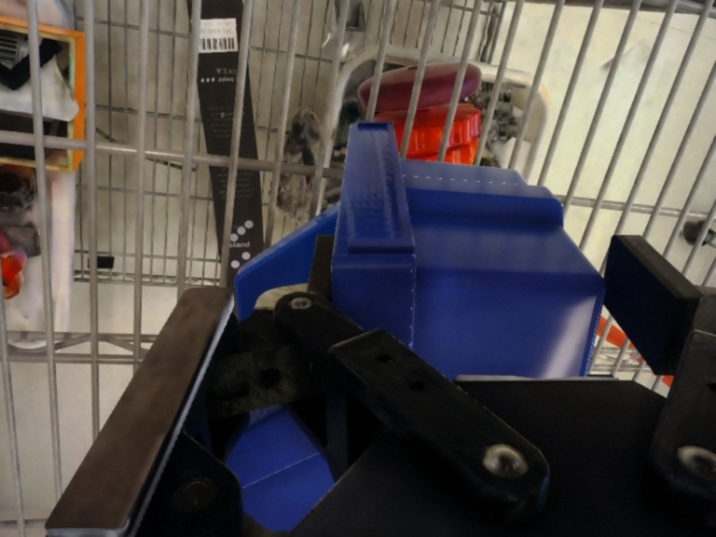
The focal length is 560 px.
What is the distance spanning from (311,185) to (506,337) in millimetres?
741

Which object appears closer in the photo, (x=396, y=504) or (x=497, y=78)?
(x=396, y=504)

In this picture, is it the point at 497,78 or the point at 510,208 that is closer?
the point at 510,208

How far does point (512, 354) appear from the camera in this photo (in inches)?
5.92

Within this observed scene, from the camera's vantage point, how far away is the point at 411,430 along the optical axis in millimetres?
80

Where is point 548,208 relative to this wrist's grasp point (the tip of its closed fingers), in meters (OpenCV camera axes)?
(0.026, -0.014, 0.006)

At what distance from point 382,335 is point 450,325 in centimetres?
5.0

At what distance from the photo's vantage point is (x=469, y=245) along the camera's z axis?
156mm

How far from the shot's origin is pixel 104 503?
0.068m

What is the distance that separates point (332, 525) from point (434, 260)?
0.276ft

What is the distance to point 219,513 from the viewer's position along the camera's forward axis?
71 mm

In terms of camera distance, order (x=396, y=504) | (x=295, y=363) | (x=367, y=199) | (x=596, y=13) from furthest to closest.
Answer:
(x=596, y=13) → (x=367, y=199) → (x=295, y=363) → (x=396, y=504)

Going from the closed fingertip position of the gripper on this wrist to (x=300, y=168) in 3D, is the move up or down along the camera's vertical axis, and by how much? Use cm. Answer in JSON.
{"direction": "up", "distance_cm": 4.3}

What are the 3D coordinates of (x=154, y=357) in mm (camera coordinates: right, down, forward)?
(-34, 15, 95)

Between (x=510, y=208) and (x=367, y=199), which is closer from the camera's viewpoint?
(x=367, y=199)

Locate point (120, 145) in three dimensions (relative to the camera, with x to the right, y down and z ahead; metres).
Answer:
(-0.104, -0.054, 0.245)

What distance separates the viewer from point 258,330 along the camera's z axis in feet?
0.390

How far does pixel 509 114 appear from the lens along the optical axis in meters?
0.827

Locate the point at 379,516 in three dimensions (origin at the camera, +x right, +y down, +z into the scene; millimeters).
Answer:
(3, 33, 73)

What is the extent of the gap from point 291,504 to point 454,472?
0.113 m

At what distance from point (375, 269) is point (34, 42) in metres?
0.184

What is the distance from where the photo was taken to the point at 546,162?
292 millimetres

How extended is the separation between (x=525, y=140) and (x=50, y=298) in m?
0.706

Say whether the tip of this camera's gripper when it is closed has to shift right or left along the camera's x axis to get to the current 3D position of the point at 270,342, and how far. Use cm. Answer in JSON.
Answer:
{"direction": "left", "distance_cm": 5.2}

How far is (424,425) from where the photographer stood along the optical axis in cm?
7.9

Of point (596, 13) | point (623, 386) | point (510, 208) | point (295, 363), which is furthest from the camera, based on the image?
point (596, 13)

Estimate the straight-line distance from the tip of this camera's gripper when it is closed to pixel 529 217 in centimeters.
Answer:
2.3
